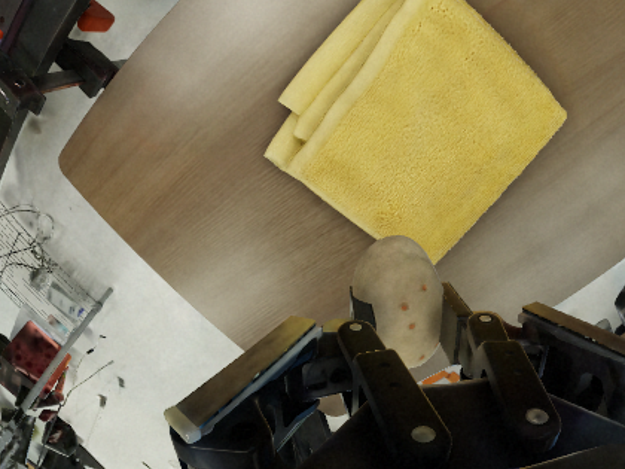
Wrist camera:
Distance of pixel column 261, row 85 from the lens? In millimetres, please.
282 millimetres

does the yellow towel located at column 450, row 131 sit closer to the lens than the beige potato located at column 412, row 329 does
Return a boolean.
false

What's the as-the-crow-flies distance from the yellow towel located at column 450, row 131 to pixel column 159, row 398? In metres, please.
1.876 metres

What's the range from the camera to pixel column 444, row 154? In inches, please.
10.7 inches

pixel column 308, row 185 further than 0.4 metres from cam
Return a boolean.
false

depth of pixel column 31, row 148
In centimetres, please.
110.5 centimetres

